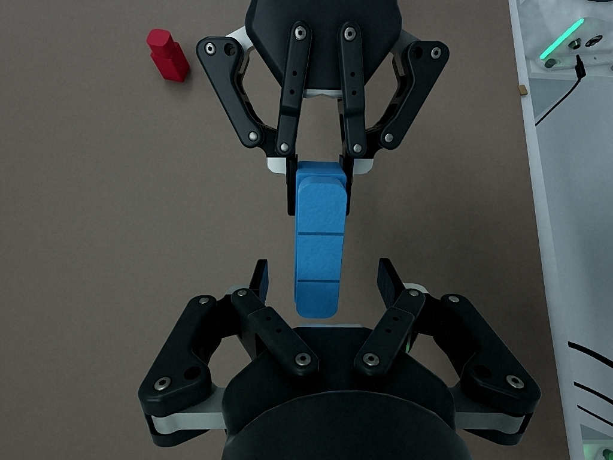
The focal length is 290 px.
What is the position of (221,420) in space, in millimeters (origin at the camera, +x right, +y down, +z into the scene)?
(-31, 68, 103)

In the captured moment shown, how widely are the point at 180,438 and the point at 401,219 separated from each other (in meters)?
0.312

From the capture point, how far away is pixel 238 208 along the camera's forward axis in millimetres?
357

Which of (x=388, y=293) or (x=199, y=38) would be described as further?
(x=199, y=38)

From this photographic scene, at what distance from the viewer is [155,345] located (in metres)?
0.314

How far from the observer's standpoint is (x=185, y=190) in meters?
0.362

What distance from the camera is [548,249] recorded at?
0.351 meters

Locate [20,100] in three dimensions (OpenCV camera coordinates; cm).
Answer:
(-39.4, -17.8, 39.4)

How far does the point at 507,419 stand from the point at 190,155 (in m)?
0.391

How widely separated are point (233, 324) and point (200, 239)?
8.66 inches

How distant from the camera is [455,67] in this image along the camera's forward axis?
418 mm

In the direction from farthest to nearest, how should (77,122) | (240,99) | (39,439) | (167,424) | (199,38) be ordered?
(199,38)
(77,122)
(39,439)
(240,99)
(167,424)

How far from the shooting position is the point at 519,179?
1.220 feet

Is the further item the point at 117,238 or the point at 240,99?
the point at 117,238

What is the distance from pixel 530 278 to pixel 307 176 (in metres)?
0.328

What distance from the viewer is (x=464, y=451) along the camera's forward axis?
0.236 ft

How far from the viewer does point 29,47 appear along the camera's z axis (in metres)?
0.418

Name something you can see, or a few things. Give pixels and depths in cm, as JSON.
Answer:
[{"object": "blue block", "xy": [325, 199], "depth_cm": 15.4}]
